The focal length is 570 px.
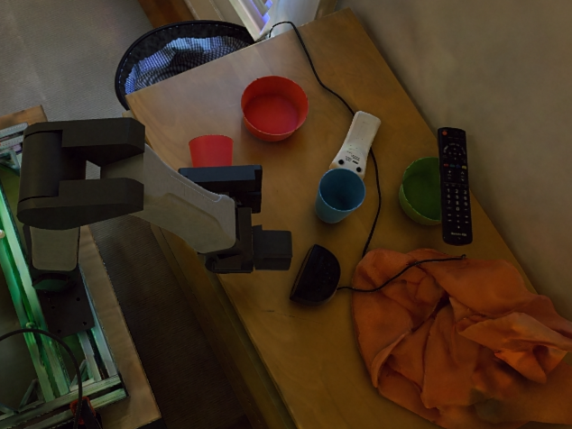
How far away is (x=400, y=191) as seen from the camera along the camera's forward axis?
1.032m

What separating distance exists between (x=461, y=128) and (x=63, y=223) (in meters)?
0.758

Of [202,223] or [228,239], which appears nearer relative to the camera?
[202,223]

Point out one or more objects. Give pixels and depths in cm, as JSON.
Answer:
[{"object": "white remote", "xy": [348, 157], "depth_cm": 102.0}, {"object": "orange towel", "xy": [482, 371], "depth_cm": 86.3}, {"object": "red bowl", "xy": [262, 113], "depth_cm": 106.2}, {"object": "black remote", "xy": [452, 207], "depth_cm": 97.0}]

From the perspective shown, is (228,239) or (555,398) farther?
(555,398)

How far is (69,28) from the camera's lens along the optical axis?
1.948 meters

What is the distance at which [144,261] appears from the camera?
169.5cm

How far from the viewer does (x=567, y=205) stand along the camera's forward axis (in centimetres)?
92.5

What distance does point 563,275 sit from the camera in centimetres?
99.5

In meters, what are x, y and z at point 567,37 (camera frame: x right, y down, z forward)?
(0.369, -0.231, 0.809)

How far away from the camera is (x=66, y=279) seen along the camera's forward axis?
773 mm

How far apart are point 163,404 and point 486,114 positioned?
112.0cm

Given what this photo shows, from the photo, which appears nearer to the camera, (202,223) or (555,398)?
(202,223)

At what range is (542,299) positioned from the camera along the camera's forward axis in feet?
2.733

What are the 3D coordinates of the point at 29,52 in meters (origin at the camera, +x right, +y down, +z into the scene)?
(-0.856, -0.537, 1.889)

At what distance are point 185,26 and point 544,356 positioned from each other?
124.2 cm

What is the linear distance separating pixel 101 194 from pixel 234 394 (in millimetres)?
1205

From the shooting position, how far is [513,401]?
87.7cm
